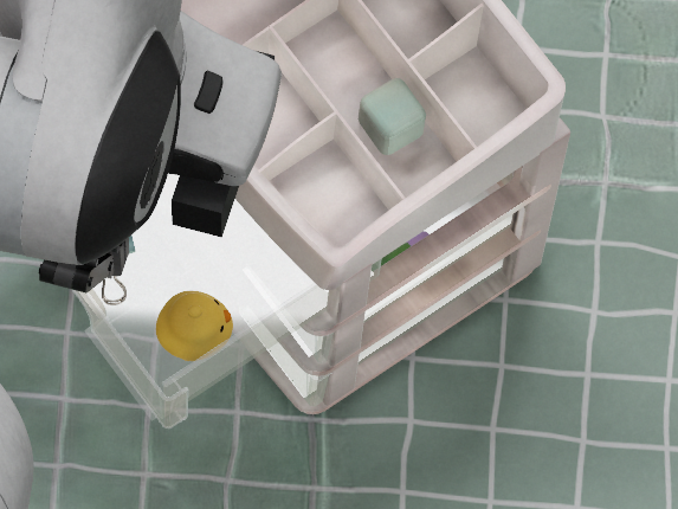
the mint green block at (393,100) depth from viewpoint - 2.50 m.
closer to viewer the spot at (0,167) vs the spot at (531,237) - The spot at (0,167).
more remote of the spot at (498,126) and the spot at (45,115) - The spot at (498,126).
